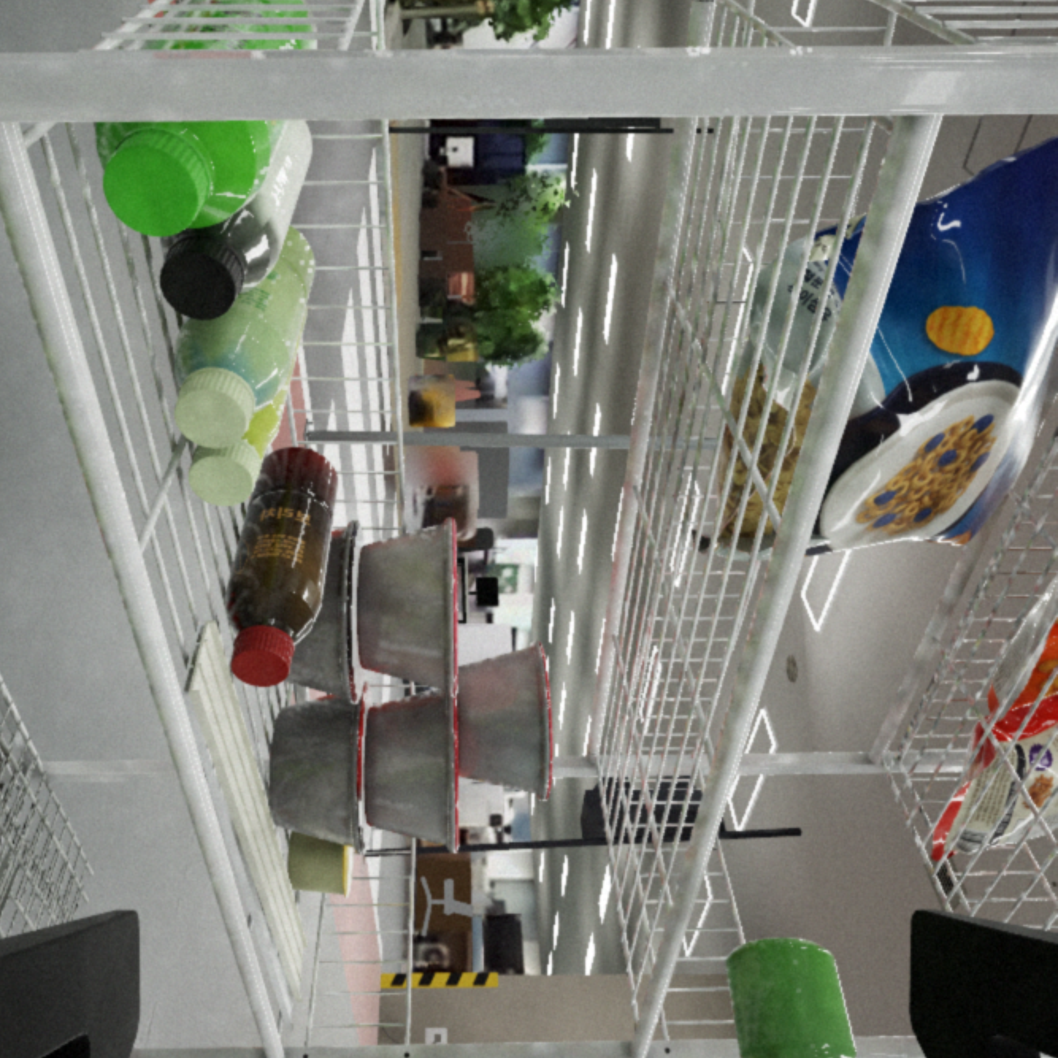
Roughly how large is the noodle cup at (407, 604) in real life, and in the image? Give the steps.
Actual size ≈ 9.8 cm
Edge pixels: (407, 533), (407, 680)
Apparent size = 680 - 533 = 147 px
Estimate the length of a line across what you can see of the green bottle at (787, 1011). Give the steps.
Actual size ≈ 5.7 cm
Edge pixels: (734, 1020), (845, 1003)
Apparent size = √((845 - 734)² + (1020 - 1003)²) = 112 px
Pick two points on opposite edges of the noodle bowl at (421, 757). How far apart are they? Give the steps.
Actual size ≈ 9.7 cm
Edge pixels: (410, 694), (410, 837)
Apparent size = 837 - 694 = 143 px
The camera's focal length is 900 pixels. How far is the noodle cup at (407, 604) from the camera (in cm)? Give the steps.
Distance from the camera = focal length · actual size / apparent size = 900 · 9.8 / 147 = 60.0 cm
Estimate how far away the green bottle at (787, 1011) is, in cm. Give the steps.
Distance from the camera = focal length · actual size / apparent size = 900 · 5.7 / 112 = 45.8 cm
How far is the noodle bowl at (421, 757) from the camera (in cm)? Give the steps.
Distance from the camera = focal length · actual size / apparent size = 900 · 9.7 / 143 = 61.0 cm
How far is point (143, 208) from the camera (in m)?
0.295
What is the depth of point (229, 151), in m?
0.311
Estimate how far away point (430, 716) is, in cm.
63.7
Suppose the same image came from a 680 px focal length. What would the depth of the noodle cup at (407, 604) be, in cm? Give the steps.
Distance from the camera = focal length · actual size / apparent size = 680 · 9.8 / 147 = 45.3 cm
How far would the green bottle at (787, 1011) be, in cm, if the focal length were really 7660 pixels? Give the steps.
Distance from the camera = focal length · actual size / apparent size = 7660 · 5.7 / 112 = 389.8 cm
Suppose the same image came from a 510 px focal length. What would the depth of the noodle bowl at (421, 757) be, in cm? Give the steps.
Distance from the camera = focal length · actual size / apparent size = 510 · 9.7 / 143 = 34.6 cm
